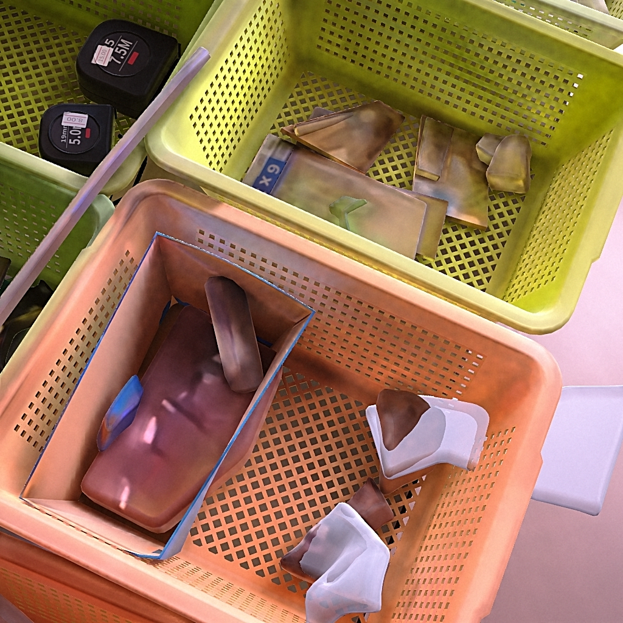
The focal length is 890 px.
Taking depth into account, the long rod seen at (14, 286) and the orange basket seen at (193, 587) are 25 cm apart.
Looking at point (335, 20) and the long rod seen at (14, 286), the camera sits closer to the long rod seen at (14, 286).
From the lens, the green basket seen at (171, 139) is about 73 cm away.
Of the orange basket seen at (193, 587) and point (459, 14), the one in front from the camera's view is the orange basket seen at (193, 587).
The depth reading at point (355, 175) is 85 cm.
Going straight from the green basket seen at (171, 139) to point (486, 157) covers 31 cm.
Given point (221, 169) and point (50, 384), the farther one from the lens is point (221, 169).
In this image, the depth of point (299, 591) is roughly 71 cm.
